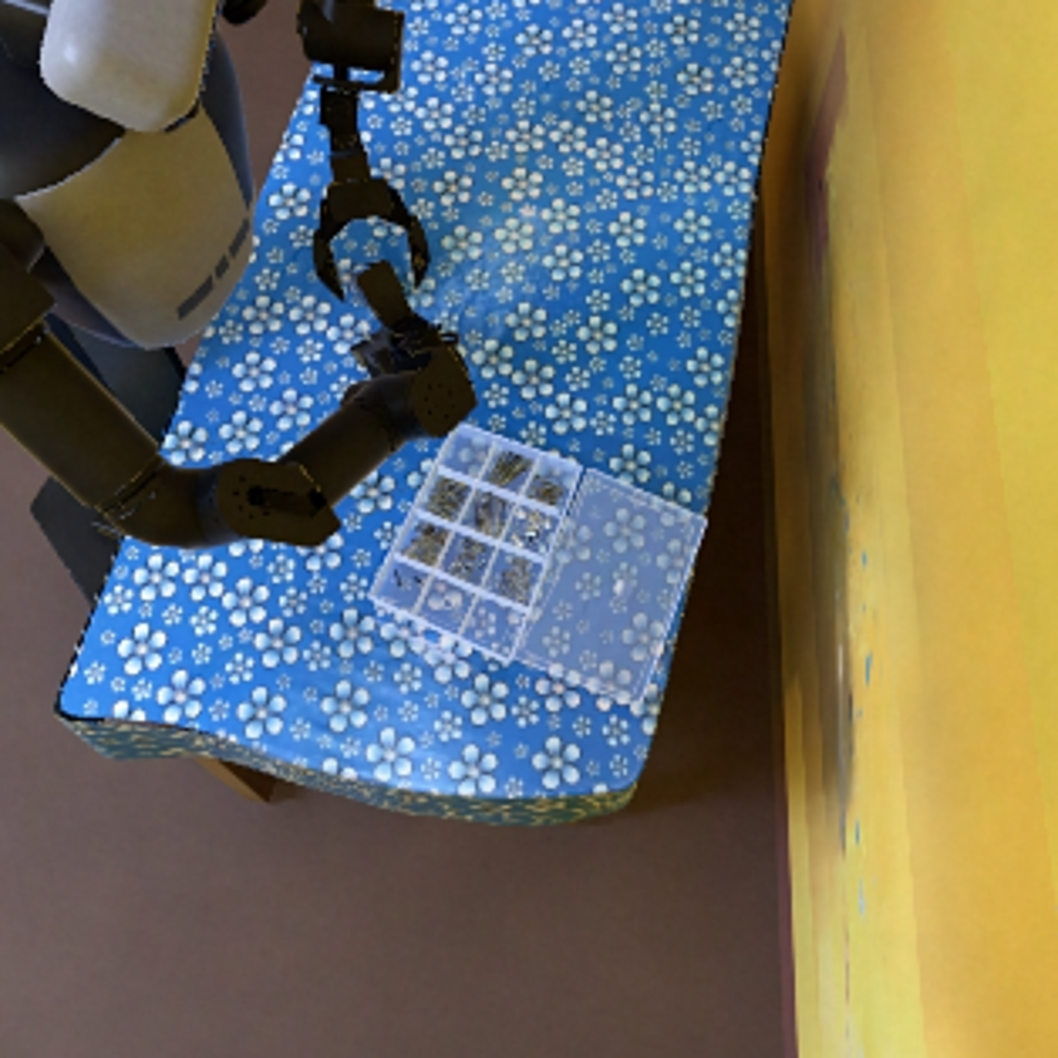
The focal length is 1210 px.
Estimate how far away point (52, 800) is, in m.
2.091
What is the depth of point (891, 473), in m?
1.431
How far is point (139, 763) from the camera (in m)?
2.125
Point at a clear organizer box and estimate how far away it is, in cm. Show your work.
Position in the image: (577, 614)
Edge pixels: (405, 519), (673, 615)
Span in the image = √((673 − 405)² + (615 − 519)²) = 285 px
Physical span ≈ 36.8 cm
Depth = focal length × physical span / span in the image = 1210 × 36.8 / 285 = 156.2 cm
